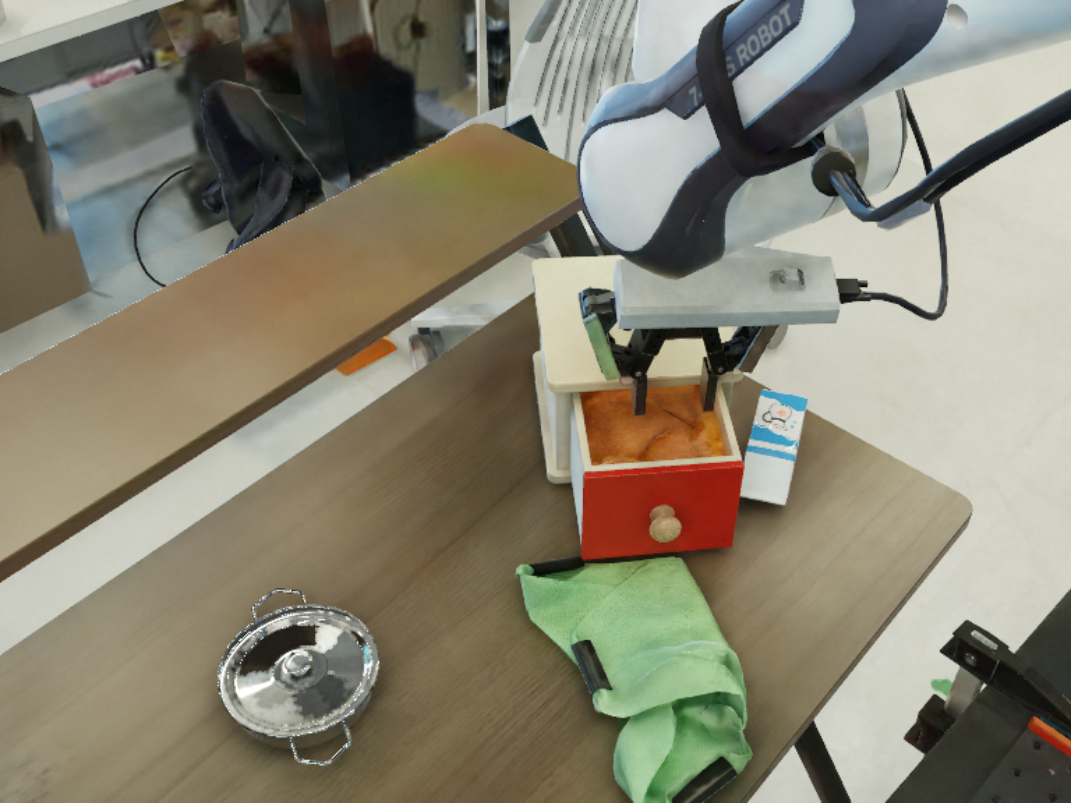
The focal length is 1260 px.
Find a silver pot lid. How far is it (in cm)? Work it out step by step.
Pixel: (311, 681)
Edges: (220, 674), (377, 674)
Apparent size = 377 − 220 = 157 px
Actual size ≈ 9.9 cm
Depth = focal length × actual size / apparent size = 1260 × 9.9 / 157 = 79.5 cm
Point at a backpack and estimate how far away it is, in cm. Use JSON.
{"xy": [251, 163], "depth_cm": 216.4}
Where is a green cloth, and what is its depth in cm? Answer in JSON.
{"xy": [670, 644], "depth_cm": 86.9}
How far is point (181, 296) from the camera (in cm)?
92.8
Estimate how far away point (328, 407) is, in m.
2.010
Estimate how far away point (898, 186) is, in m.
2.638
